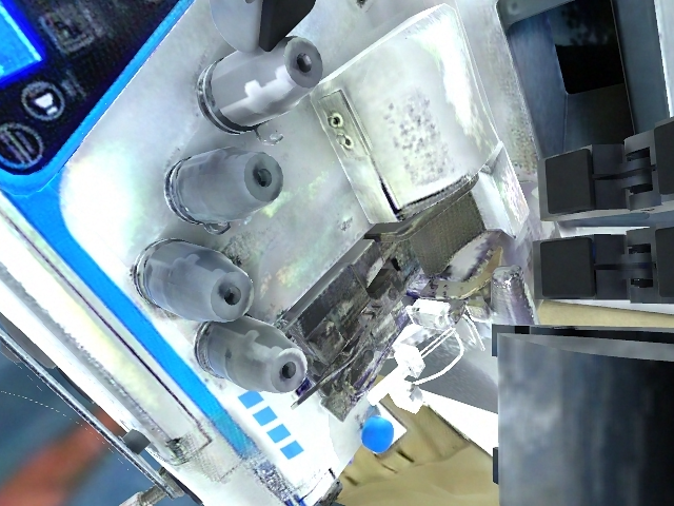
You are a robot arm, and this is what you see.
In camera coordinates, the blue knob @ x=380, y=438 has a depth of 8.2 in.
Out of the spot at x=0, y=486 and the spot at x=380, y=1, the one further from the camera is the spot at x=0, y=486.
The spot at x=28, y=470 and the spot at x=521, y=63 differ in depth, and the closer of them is the spot at x=521, y=63.
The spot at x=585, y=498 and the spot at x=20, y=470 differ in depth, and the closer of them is the spot at x=585, y=498.
